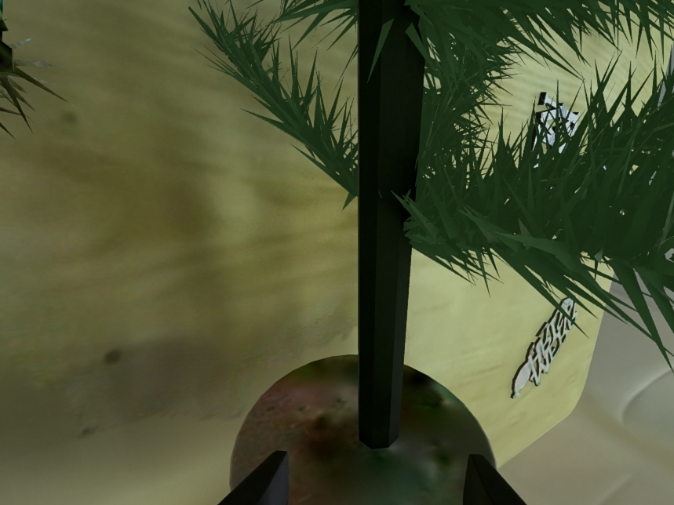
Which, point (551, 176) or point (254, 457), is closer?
point (551, 176)

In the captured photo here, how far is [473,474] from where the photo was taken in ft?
0.309

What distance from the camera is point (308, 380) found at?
0.503 feet

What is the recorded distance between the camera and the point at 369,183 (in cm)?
8.7

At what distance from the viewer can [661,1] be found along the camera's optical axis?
2.12 inches

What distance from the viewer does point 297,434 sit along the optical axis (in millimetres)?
135

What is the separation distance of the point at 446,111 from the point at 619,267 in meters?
0.081

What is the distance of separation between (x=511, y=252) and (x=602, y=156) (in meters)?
0.044

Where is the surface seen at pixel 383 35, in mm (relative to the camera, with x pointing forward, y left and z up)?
(70, -7, 33)

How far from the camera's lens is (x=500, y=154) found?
96 millimetres

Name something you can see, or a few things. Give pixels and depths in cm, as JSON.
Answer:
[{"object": "small green artificial tree", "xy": [347, 417], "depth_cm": 13.8}]

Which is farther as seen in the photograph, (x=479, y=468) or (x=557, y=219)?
(x=479, y=468)

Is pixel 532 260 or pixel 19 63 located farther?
pixel 19 63

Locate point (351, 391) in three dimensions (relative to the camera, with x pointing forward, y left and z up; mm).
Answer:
(147, -5, -43)

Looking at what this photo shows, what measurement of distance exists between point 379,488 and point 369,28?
0.104 meters

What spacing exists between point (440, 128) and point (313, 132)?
3.2 centimetres

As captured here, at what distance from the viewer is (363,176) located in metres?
0.088

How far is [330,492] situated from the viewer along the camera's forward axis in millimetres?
118
